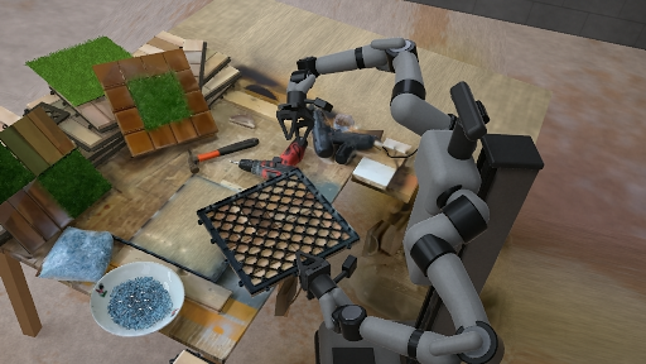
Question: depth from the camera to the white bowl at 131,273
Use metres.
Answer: 1.56 meters

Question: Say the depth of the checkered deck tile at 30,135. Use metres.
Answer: 1.66 meters

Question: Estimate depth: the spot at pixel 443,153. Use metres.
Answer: 1.42 meters

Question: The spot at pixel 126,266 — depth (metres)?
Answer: 1.56 meters

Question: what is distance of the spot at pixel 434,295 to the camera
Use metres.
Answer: 1.80 meters

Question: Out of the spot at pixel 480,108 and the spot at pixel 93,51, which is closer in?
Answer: The spot at pixel 480,108

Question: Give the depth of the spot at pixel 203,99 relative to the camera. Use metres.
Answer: 2.04 meters

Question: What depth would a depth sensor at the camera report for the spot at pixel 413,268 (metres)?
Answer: 1.62 meters

